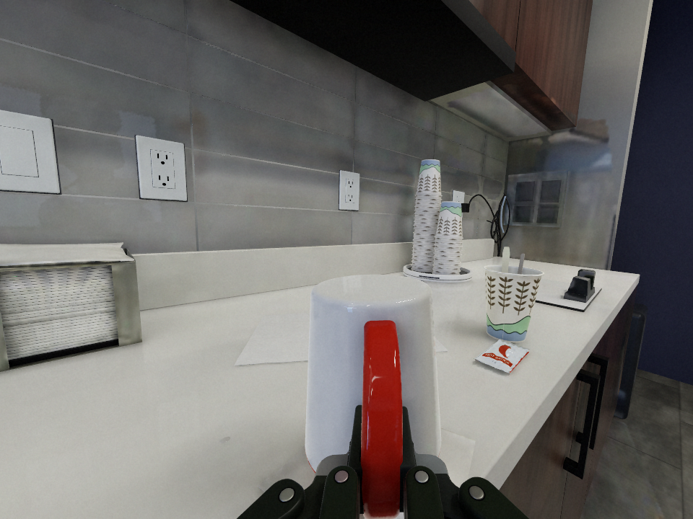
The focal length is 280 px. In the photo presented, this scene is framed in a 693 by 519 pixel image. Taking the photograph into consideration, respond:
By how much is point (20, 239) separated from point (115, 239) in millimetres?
104

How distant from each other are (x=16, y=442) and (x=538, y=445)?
559 millimetres

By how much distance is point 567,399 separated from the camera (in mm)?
464

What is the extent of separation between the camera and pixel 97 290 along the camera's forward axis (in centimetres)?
41.7

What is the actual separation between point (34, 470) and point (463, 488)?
11.81 inches

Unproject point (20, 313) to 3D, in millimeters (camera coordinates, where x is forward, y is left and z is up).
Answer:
(382, 368, -63)

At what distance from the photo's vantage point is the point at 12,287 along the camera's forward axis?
37.4 cm

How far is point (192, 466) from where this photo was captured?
0.226 meters

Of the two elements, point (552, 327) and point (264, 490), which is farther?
point (552, 327)

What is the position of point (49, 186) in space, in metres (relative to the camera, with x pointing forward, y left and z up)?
(0.503, 0.447, 0.113)

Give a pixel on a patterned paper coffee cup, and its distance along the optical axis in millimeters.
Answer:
(516, 311), 403 millimeters

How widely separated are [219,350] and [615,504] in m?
1.615

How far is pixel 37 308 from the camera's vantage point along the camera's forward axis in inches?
15.34

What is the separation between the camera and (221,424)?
269 millimetres

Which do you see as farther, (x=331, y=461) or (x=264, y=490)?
(x=264, y=490)

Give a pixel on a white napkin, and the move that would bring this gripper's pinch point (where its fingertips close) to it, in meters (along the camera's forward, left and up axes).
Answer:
(273,343), offset (0.277, 0.119, -0.034)

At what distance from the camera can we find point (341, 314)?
15.2cm

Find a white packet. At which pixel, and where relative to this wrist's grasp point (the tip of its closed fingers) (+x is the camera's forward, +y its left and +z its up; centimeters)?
(501, 359), offset (19.9, -18.6, -4.4)

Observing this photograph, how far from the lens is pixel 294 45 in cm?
69.6
